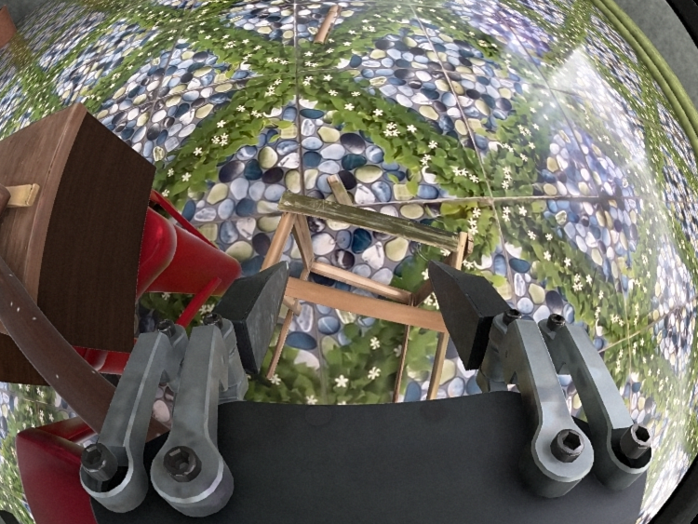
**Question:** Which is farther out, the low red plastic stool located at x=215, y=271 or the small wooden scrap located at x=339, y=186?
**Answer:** The small wooden scrap.

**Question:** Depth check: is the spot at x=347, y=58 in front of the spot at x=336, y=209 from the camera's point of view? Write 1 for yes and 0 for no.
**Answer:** 0

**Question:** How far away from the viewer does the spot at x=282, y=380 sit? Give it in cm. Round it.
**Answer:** 50 centimeters.

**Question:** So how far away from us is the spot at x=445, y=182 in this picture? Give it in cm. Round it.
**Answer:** 61 centimeters.

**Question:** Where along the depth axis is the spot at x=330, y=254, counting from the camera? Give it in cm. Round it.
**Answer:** 55 centimeters.

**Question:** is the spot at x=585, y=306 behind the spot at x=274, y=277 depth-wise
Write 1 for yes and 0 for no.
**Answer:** 1

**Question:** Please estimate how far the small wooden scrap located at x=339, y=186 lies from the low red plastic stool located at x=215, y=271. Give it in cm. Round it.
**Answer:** 28 centimeters.

